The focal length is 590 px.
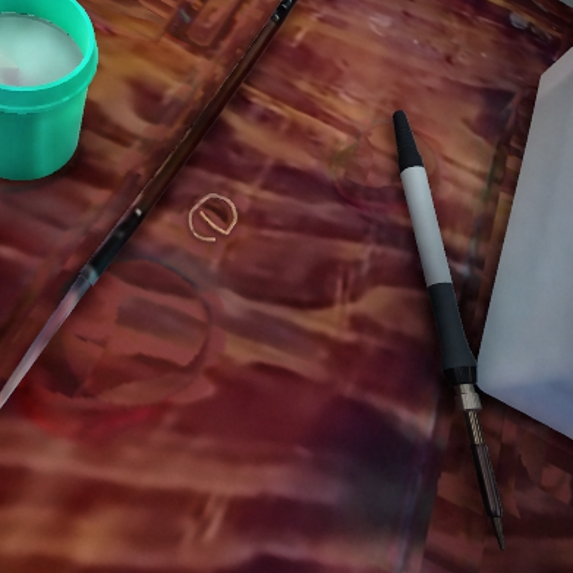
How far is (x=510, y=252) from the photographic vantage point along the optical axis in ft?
1.105

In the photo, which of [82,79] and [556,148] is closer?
[82,79]

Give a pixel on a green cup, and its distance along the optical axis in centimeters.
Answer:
(24, 101), 20.7 centimeters

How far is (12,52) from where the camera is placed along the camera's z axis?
23.0 cm

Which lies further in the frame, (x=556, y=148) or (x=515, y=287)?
(x=556, y=148)

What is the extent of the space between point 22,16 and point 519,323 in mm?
269

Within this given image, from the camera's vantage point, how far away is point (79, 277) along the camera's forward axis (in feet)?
0.836

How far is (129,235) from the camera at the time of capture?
27.1 centimetres

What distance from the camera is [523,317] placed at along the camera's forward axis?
296mm

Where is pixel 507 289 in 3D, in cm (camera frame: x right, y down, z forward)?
(11.4, 0.0, 32.1)

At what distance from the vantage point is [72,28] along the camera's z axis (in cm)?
23.5

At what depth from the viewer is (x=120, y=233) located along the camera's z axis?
0.876 ft

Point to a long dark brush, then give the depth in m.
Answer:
(208, 116), 0.307 m

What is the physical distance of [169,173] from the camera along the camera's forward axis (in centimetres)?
28.7

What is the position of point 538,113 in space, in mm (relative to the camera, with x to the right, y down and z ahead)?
(162, -114, 388)

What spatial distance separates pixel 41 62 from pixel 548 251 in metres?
0.254

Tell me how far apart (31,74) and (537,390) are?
0.862ft

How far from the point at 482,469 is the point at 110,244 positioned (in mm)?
201
